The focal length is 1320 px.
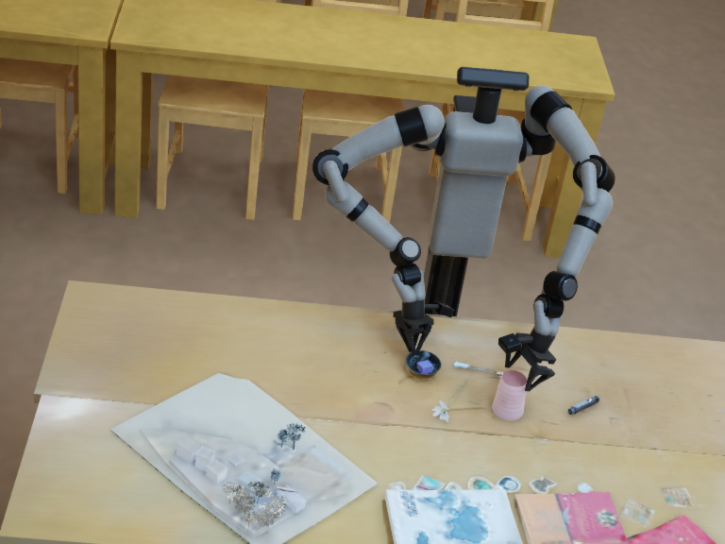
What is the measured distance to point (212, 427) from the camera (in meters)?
3.080

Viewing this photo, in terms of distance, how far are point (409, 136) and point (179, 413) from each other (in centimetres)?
86.6

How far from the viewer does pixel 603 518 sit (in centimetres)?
297.1

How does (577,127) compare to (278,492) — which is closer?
(278,492)

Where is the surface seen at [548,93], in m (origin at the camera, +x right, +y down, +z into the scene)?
(0.464, -0.445, 3.277)

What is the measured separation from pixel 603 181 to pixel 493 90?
1.229 ft

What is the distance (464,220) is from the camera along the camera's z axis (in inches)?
137.08

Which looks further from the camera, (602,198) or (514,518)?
(602,198)

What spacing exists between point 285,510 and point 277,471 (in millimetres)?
90

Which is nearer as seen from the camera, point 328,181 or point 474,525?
point 474,525

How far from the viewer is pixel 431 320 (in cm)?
328.6

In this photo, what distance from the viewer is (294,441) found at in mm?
3033

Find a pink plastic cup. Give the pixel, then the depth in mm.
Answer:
(512, 394), 3187 mm

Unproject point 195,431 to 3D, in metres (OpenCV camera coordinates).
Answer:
(-0.387, 0.370, 3.063)

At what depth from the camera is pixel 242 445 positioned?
3.024 metres

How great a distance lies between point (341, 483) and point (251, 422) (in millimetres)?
278

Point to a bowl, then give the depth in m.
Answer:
(410, 359), 3.340 m

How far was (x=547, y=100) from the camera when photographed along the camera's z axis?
326.2cm

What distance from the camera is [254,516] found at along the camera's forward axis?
9.195ft
